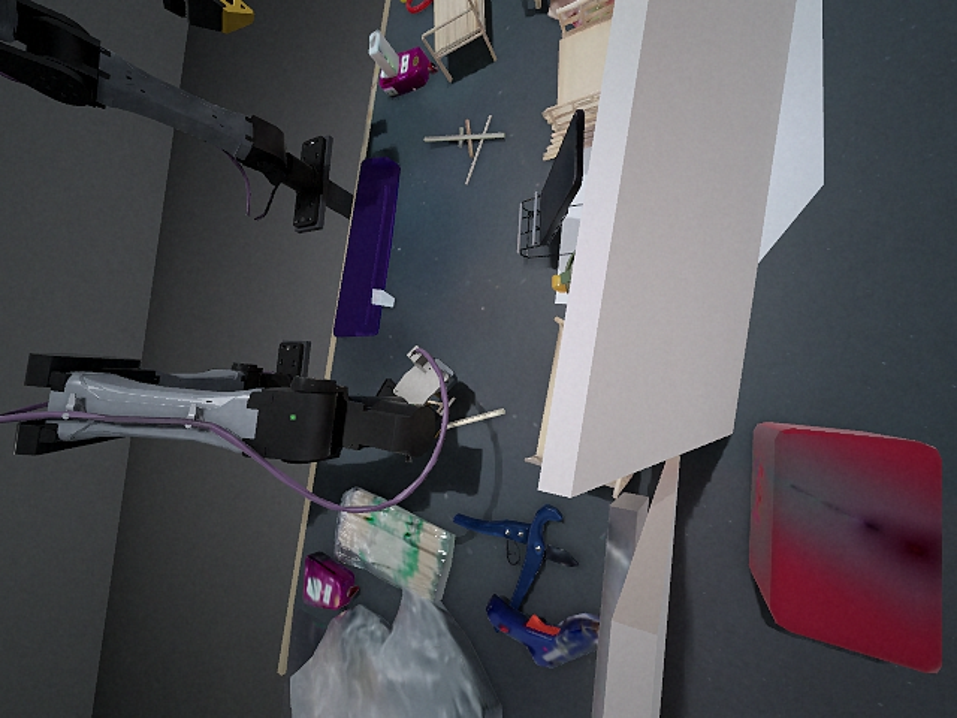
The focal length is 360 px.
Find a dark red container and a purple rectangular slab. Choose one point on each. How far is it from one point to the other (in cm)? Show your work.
Dark red container: at (847, 552), depth ≈ 28.7 cm
Purple rectangular slab: at (373, 211), depth ≈ 72.7 cm
Gap across the image ≈ 67.2 cm
Depth gap = 72.7 - 28.7 = 44.0 cm
Total distance = √(gap across the image² + depth gap²) = √(67.2² + 44.0²) = 80.3 cm
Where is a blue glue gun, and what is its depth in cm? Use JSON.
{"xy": [554, 643], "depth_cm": 46.6}
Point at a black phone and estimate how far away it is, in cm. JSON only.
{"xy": [565, 181], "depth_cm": 37.9}
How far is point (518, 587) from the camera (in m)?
0.51
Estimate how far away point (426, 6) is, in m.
0.72
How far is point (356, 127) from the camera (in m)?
1.89
